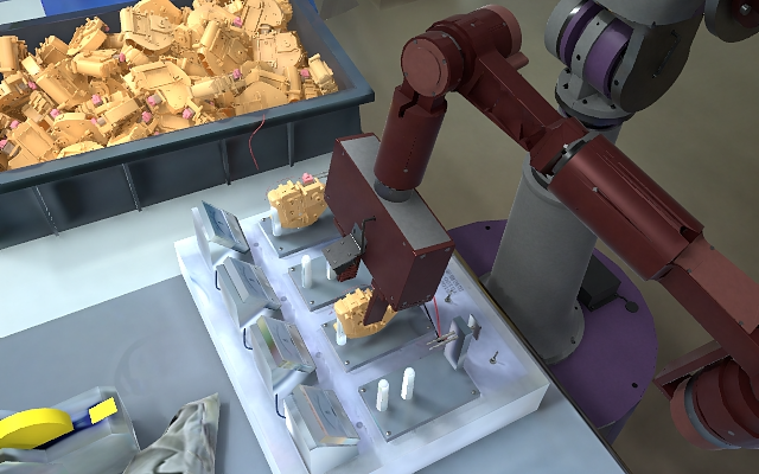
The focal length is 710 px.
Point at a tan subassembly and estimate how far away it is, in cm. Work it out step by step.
Position in the image: (316, 65)
Edge pixels: (310, 58), (333, 92)
Span in pixels = √((333 - 310)² + (92 - 58)²) = 41 px
Physical span ≈ 6.3 cm
Distance from the camera = focal length × physical span / span in pixels = 710 × 6.3 / 41 = 109.1 cm
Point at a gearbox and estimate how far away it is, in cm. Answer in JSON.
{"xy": [90, 37], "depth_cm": 112.1}
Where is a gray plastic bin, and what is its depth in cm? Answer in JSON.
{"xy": [144, 165], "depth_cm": 100.8}
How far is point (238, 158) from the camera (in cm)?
108.0
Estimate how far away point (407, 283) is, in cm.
64.2
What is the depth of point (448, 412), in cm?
78.9
